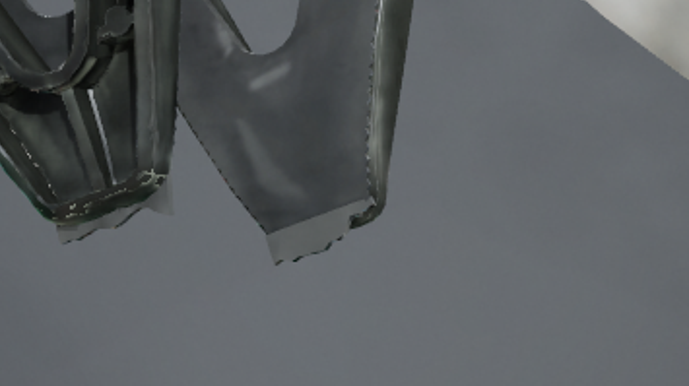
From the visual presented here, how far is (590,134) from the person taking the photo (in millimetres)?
1672

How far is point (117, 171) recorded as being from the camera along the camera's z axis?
1.399 feet

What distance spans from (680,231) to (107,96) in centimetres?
121.9

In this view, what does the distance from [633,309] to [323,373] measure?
0.12m

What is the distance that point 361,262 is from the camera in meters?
1.61

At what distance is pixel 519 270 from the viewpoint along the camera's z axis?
5.299 feet

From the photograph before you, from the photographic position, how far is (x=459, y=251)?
1.62 m

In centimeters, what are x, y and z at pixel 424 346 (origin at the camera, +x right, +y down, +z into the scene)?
(2.8, 5.5, 158.2)

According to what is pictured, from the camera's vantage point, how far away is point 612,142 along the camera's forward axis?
5.480 feet

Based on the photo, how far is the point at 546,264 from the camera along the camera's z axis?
1.62 meters

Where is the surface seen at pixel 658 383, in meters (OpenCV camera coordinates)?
(0.111, 0.067, 1.580)

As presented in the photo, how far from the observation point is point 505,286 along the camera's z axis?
160.8cm

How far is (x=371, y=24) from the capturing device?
0.46 metres

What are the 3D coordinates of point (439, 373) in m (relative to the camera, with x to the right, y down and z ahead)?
(0.034, 0.064, 1.573)
